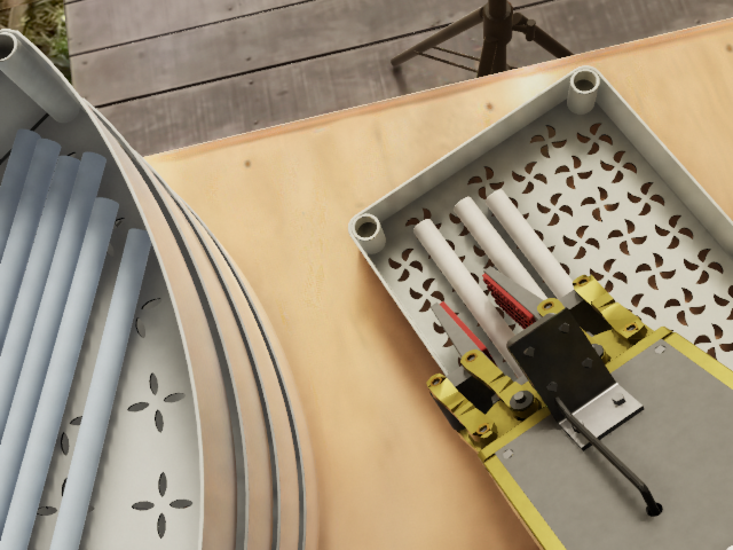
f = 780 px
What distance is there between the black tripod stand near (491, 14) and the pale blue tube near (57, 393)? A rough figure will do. 68 cm
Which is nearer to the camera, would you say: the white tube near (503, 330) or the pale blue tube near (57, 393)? The pale blue tube
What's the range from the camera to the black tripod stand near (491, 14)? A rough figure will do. 84 cm
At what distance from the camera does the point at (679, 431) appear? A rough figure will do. 27 cm
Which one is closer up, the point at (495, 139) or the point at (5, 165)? The point at (5, 165)
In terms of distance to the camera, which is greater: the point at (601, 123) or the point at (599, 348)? The point at (601, 123)
